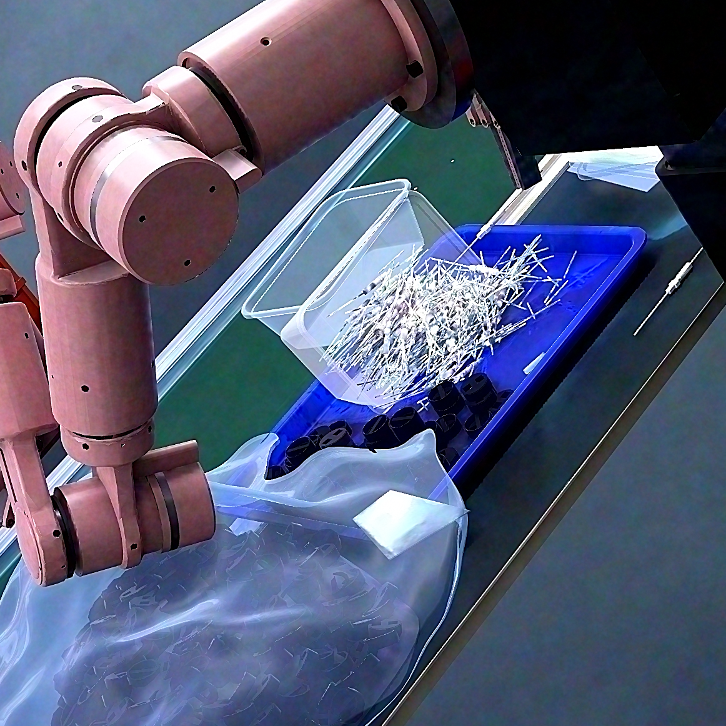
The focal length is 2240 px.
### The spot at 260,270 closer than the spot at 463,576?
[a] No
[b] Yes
[a] No

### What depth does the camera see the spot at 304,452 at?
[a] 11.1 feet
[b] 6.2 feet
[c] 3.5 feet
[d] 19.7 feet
[b] 6.2 feet

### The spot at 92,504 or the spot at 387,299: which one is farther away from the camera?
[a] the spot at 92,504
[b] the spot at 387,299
[b] the spot at 387,299

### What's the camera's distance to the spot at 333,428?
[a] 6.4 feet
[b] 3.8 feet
[a] 6.4 feet

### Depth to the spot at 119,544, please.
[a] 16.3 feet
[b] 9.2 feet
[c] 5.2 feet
[c] 5.2 feet

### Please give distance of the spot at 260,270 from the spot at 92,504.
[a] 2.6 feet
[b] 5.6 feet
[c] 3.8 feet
[a] 2.6 feet

